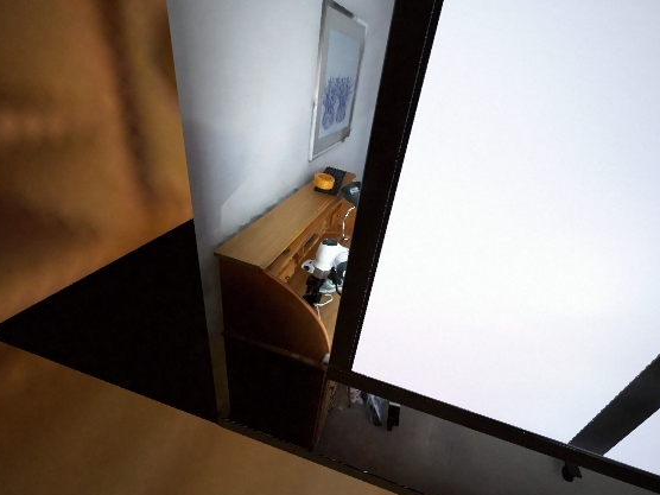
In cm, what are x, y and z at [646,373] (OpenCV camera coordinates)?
(92.0, 36.7, 78.4)

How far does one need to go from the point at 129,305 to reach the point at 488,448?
2.648m

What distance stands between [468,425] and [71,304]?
270.3 cm

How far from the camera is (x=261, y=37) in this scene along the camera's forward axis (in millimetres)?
1141

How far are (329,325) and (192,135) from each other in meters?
0.977

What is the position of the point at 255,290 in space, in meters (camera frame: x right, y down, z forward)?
(-0.280, 0.167, 1.231)

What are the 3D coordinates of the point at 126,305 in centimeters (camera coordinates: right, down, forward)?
(-148.2, 43.1, 245.6)

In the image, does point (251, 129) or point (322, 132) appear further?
point (322, 132)

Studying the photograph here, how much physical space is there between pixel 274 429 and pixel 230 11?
1846mm

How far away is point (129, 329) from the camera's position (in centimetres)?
227.7

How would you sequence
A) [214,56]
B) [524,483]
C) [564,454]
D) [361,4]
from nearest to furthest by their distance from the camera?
[214,56] → [564,454] → [524,483] → [361,4]

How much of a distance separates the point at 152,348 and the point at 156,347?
0.065 feet

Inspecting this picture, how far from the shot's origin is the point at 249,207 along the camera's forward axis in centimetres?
140.8

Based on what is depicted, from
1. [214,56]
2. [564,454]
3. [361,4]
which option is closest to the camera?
[214,56]

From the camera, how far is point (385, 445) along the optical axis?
5.689ft

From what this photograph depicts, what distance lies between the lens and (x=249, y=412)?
1.691 metres

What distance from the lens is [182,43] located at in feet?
2.783

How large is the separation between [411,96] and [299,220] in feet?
2.930

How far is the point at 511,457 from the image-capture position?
5.623 ft

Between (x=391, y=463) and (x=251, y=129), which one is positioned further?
(x=391, y=463)

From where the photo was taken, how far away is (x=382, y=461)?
166.6 cm

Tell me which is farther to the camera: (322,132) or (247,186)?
(322,132)

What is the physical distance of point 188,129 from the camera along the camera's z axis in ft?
3.125
